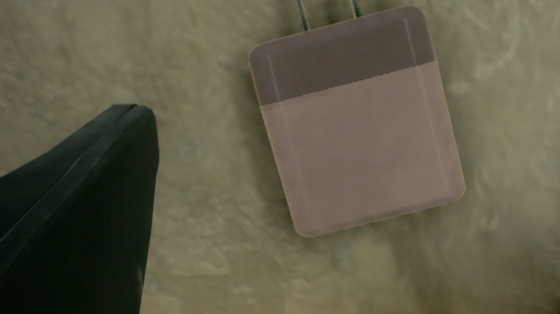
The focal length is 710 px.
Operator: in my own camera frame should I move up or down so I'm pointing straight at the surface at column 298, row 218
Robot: down
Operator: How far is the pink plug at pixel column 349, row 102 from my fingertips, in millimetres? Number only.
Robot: 33
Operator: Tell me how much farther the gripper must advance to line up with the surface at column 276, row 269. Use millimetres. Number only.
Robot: 48
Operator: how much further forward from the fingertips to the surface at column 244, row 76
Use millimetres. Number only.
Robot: 62
